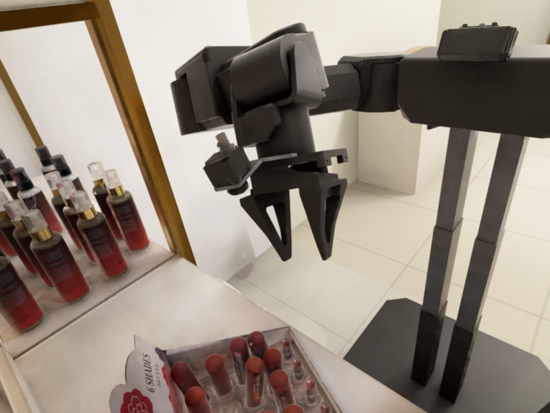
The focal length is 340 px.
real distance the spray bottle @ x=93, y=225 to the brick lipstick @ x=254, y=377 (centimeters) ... 40.4
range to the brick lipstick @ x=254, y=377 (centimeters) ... 37.7
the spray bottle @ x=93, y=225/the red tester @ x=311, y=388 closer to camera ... red tester
